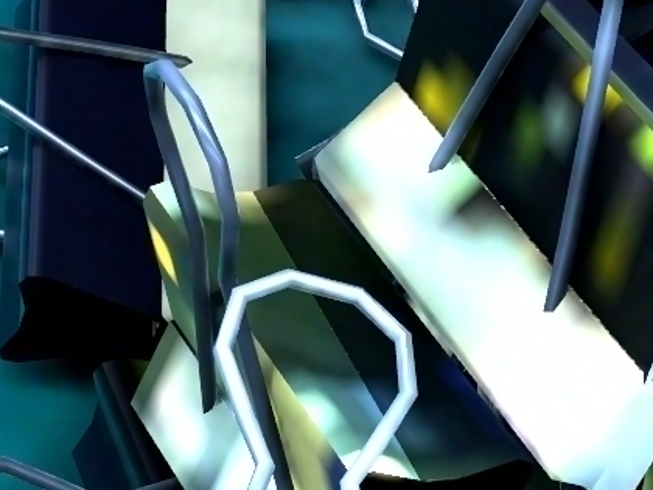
- 3D dist pixel x=252, y=227 to pixel x=535, y=38: 3.9 cm
- d(pixel x=381, y=433, pixel x=341, y=95): 9.4 cm
- distance from pixel x=433, y=425 to pixel x=125, y=91: 7.2 cm
- farther from camera (pixel x=341, y=95 vs pixel x=535, y=38): pixel x=341, y=95
